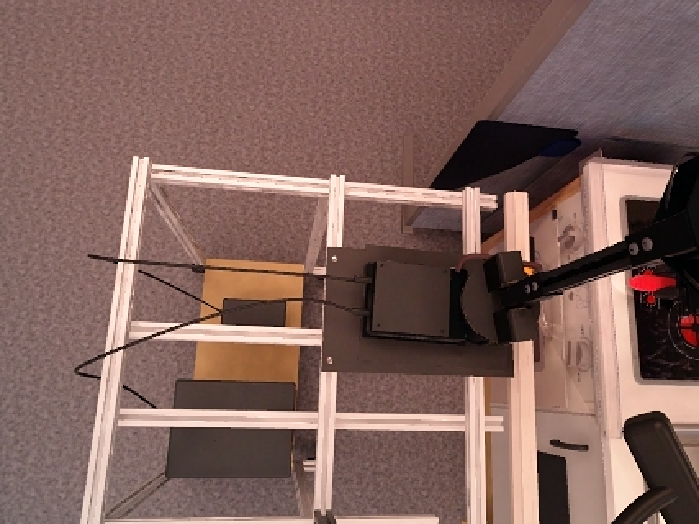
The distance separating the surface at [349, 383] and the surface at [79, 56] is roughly 3.6 feet.
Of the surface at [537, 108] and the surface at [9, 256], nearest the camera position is the surface at [537, 108].
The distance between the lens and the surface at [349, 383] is 4.3 feet.
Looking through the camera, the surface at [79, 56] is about 4.6 feet away.
